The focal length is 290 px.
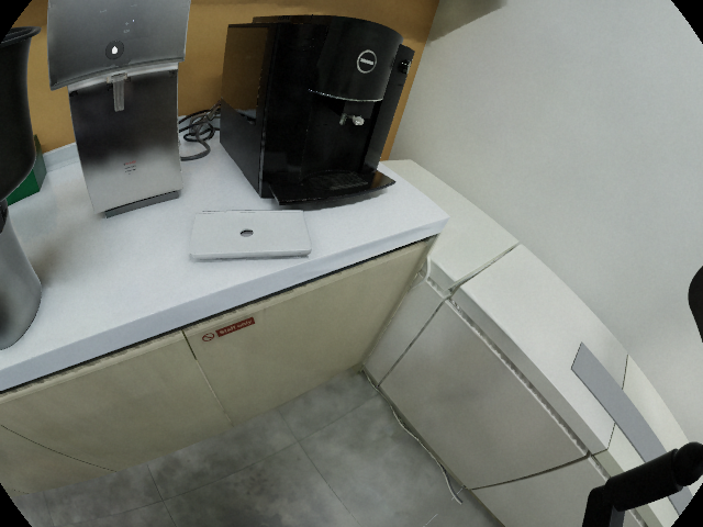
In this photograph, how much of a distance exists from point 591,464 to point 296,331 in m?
0.83

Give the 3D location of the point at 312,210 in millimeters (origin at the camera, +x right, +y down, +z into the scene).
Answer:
(-72, -98, 516)

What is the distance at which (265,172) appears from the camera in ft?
1.52

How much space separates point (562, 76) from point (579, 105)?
4.33 inches

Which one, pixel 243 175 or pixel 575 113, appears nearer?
pixel 243 175

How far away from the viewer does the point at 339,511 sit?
2.486 feet

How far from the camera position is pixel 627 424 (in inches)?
16.34

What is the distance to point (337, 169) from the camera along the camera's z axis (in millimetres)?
581

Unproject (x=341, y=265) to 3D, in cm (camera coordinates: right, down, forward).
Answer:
(-1.8, 0.3, 48.5)

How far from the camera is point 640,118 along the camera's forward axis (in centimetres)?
43.5

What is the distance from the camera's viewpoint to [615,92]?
470 mm

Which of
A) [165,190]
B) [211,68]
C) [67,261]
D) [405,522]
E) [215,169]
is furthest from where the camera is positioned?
[405,522]

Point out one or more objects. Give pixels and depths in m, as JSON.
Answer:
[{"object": "cabinet door", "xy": [144, 417], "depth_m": 0.437}, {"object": "grey rectangular slab", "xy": [289, 226], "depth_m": 0.425}, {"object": "light grey slab", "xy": [227, 256], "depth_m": 0.367}, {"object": "black coffee machine", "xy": [337, 79], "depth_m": 0.376}]

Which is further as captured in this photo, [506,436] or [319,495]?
[319,495]

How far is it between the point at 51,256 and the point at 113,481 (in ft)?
3.12

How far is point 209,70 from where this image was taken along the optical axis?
595 mm

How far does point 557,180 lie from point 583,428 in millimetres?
736

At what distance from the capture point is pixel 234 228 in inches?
15.54
